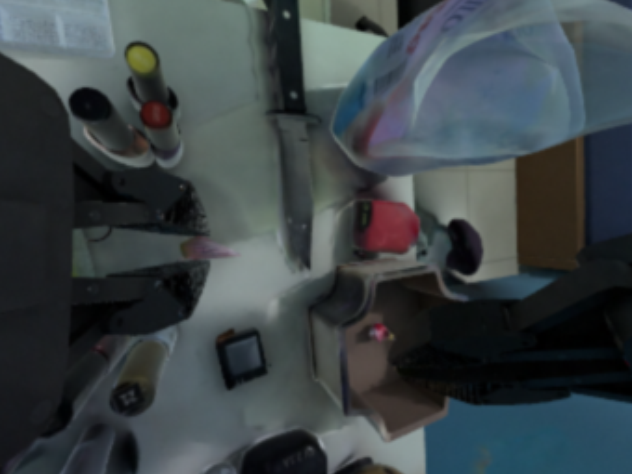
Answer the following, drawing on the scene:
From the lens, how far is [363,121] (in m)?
0.206

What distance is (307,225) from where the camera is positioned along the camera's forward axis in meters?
0.245

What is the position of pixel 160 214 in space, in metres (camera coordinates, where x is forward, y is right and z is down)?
(0.123, -0.069, -0.010)

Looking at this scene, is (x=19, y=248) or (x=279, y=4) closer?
(x=19, y=248)

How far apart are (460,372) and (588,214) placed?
63.63 inches

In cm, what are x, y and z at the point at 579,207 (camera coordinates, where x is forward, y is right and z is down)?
(133.8, 120.9, -14.3)

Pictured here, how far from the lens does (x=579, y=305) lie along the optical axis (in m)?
0.131

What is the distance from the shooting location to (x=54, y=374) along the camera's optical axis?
63 millimetres

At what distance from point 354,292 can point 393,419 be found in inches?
4.38

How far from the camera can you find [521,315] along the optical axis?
0.507 feet

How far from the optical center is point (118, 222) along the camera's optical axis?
9.9 centimetres

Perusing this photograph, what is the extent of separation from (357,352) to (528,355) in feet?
0.493

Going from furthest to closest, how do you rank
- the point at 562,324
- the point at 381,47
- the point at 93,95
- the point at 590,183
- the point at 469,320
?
the point at 590,183, the point at 381,47, the point at 469,320, the point at 562,324, the point at 93,95

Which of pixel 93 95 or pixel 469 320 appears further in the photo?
pixel 469 320

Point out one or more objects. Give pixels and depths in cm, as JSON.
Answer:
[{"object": "translucent bag", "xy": [428, 108], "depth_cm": 11.1}, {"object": "clear compartment box", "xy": [23, 15], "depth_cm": 16.4}, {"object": "black handled knife", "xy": [279, 2], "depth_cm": 22.1}]

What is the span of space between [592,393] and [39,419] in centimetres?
23.6

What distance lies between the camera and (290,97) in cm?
22.7

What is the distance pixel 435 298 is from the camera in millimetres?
282
